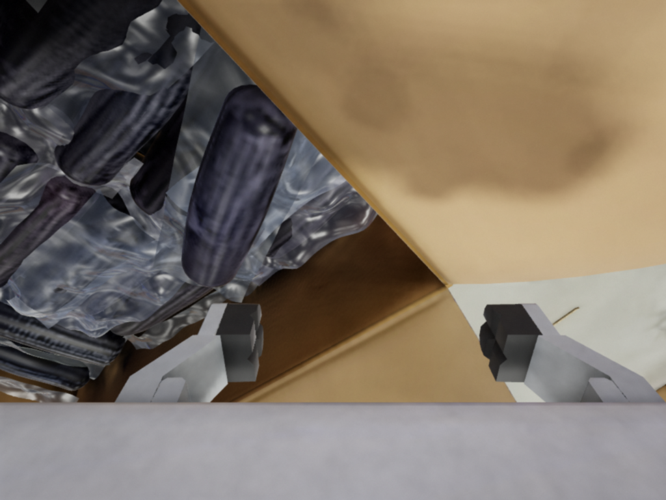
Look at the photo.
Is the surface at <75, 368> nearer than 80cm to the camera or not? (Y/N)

Y

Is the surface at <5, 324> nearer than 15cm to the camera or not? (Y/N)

N

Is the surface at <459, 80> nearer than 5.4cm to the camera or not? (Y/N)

N

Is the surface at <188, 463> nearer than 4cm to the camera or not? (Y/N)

N

